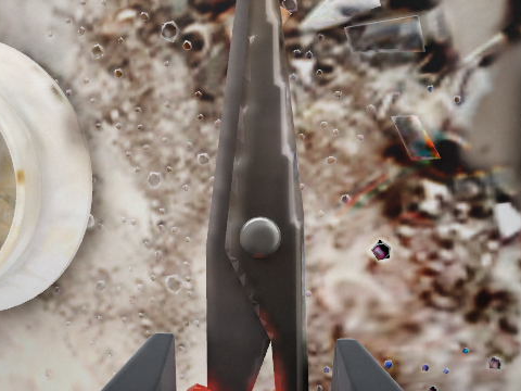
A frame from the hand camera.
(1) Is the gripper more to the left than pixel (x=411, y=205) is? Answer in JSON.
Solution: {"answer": true}
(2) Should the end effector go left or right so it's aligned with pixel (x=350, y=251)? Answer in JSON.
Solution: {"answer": "right"}
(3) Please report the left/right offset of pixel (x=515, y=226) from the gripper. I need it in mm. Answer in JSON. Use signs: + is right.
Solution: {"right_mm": 57}
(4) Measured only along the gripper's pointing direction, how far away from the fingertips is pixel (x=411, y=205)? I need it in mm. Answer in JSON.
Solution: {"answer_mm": 72}
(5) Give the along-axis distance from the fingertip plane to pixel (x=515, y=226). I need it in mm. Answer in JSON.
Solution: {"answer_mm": 65}
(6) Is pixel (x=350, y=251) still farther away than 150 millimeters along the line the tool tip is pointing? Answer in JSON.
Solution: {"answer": false}
